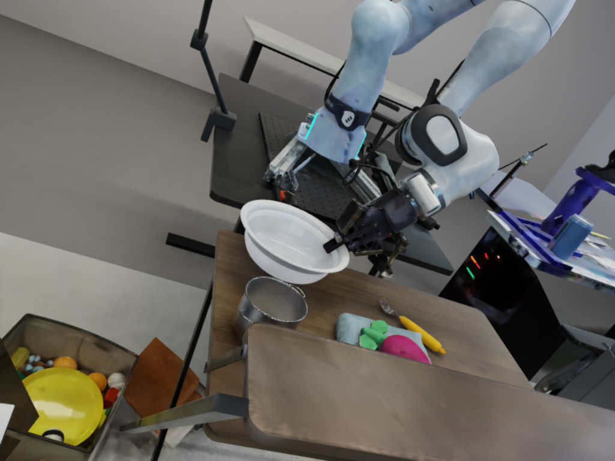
the white basin located at column 272, row 245 observed depth	914 mm
the blue can located at column 559, row 247 observed depth	1486 mm
point column 322, row 162 observed depth	1370 mm
point column 332, row 290 observed depth	899 mm
point column 358, row 383 observed depth	510 mm
point column 179, row 400 observed depth	1262 mm
depth diff point column 465, row 376 - point column 427, row 445	128 mm
